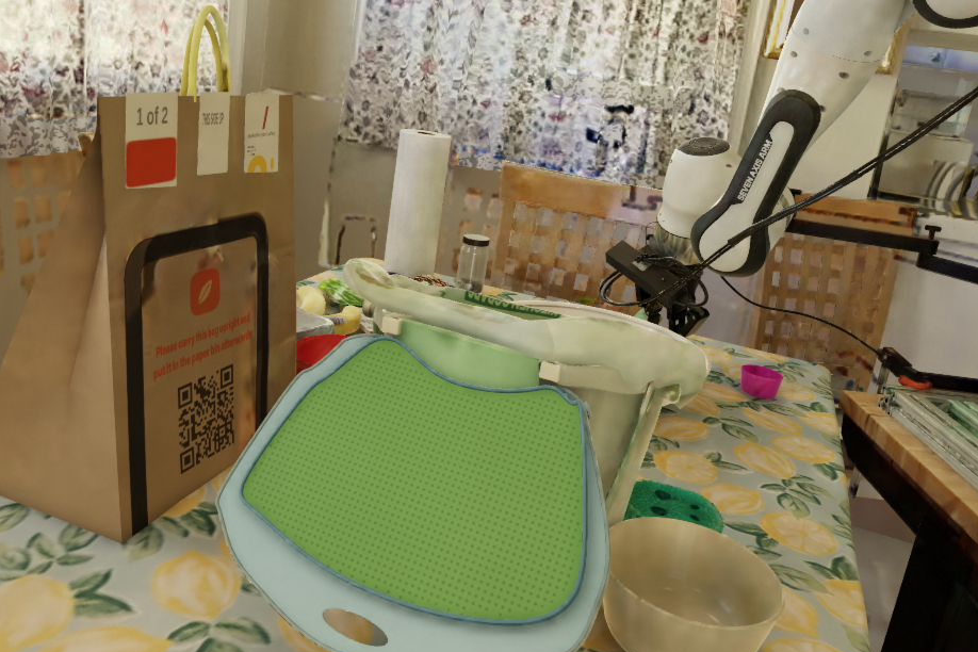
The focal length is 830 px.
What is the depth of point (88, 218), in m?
0.677
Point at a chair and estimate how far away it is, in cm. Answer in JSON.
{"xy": [877, 324], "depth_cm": 221.1}
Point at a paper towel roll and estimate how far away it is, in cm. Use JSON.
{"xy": [423, 222], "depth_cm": 155.3}
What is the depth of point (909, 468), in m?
1.104
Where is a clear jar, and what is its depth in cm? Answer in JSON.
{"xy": [474, 272], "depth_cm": 154.5}
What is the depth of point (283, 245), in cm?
89.5
